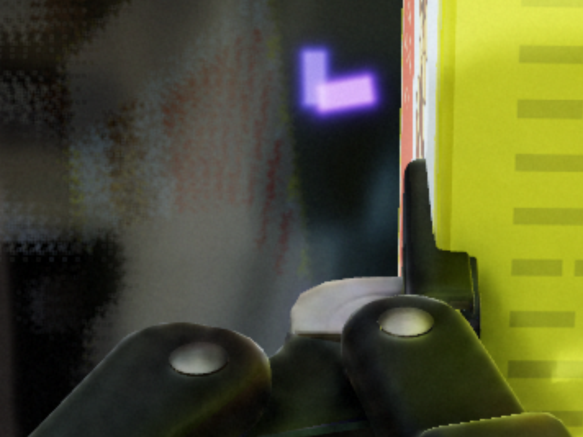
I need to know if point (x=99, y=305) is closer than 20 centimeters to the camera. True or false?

false

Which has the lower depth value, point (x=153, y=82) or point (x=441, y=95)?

point (x=441, y=95)

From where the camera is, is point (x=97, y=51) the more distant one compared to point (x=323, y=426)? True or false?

true

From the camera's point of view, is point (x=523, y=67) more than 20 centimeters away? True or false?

false

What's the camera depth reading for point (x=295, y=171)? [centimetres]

30.6 centimeters

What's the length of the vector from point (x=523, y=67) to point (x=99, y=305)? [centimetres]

17.5 centimeters

